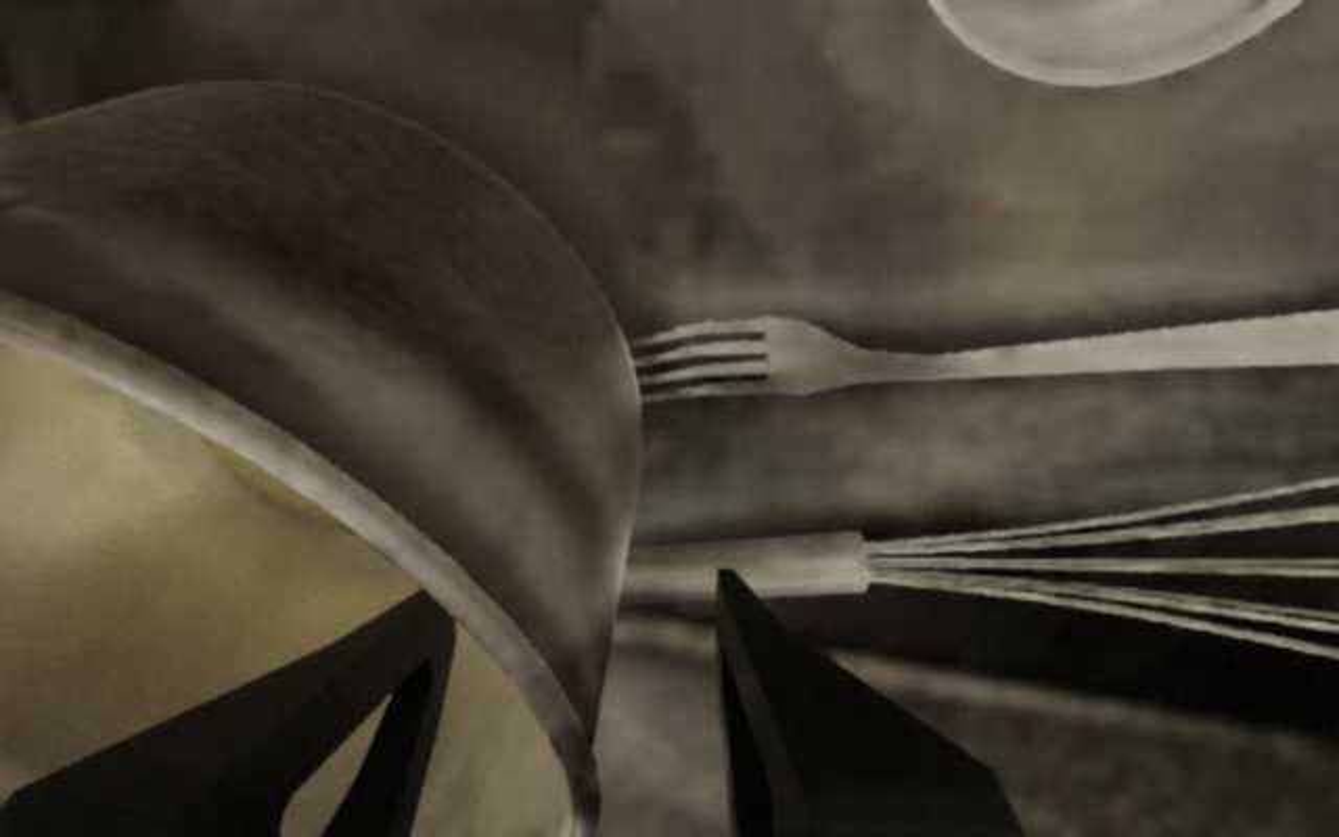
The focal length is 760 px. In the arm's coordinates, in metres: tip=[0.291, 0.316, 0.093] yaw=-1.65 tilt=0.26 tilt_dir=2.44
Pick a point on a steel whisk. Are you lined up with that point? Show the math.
Steel whisk: at (674, 568)
Going straight down, the gripper lands at: (636, 427)
Gap right in the picture: about 0.007 m
Gap up in the picture: about -0.069 m
Picture right, in the arm's axes = (cos(yaw), sin(yaw)) = (cos(-1.65), sin(-1.65)) = (-0.079, -0.997)
Picture up, in the arm's axes = (-sin(yaw), cos(yaw)) = (0.997, -0.079)
Move = gap right * picture right + gap up * picture up = 0.007 * (-0.079, -0.997) + (-0.069) * (0.997, -0.079) = (-0.069, -0.002) m
Goal = tip + move = (0.291, 0.316) + (-0.069, -0.002) = (0.222, 0.314) m
Distance to move = sqrt((-0.069)^2 + (-0.002)^2) = 0.069 m
Lined up (within 0.02 m)? 0.069 >= 0.02, so no
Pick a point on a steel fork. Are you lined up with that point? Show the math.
Steel fork: at (1304, 342)
Going straight down, the gripper lands at: (636, 427)
Gap right in the picture: about 0.155 m
Gap up in the picture: about 0.022 m
Picture right, in the arm's axes = (cos(yaw), sin(yaw)) = (cos(-1.65), sin(-1.65)) = (-0.079, -0.997)
Picture up, in the arm's axes = (-sin(yaw), cos(yaw)) = (0.997, -0.079)
Move = gap right * picture right + gap up * picture up = 0.155 * (-0.079, -0.997) + 0.022 * (0.997, -0.079) = (0.010, -0.156) m
Goal = tip + move = (0.291, 0.316) + (0.010, -0.156) = (0.301, 0.160) m
Distance to move = sqrt(0.010^2 + (-0.156)^2) = 0.156 m
Lined up (within 0.02 m)? 0.156 >= 0.02, so no
